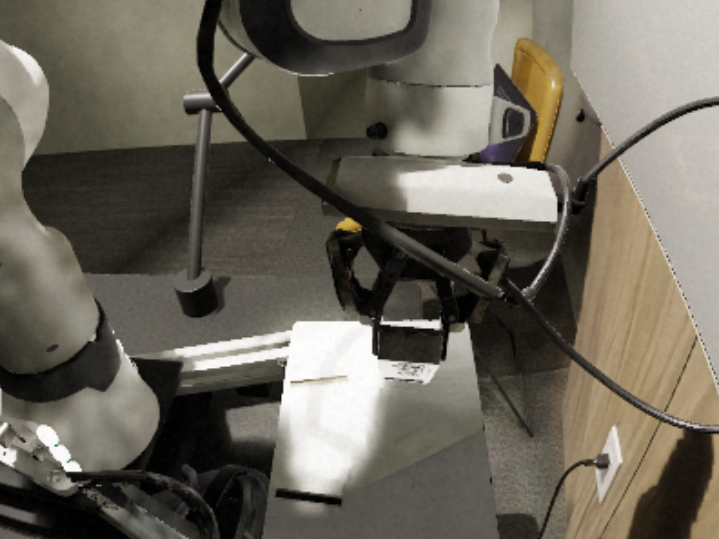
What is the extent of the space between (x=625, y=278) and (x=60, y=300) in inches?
35.82

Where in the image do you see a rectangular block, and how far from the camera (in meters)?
[409, 345], 0.459 meters

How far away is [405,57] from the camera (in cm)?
34.4

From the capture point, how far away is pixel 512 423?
167.2cm

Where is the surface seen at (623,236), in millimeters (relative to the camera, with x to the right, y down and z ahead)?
(481, -54, 1004)

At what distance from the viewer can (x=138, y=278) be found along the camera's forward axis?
88.7 centimetres

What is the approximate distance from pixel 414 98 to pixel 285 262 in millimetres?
2045

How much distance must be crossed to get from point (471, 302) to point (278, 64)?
24.0cm

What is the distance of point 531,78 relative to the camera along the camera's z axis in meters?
1.228

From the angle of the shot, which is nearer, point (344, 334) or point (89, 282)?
point (344, 334)

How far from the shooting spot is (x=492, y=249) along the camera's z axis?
1.460 ft

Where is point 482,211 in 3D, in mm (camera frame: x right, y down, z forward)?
(69, -32, 328)

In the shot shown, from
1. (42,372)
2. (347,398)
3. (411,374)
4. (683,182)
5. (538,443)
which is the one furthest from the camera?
(538,443)

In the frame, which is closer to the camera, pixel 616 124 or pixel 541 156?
pixel 616 124

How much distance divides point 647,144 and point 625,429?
0.489m

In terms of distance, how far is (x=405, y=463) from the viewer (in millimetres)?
525

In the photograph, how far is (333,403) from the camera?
583 mm

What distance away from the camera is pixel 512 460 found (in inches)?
61.98
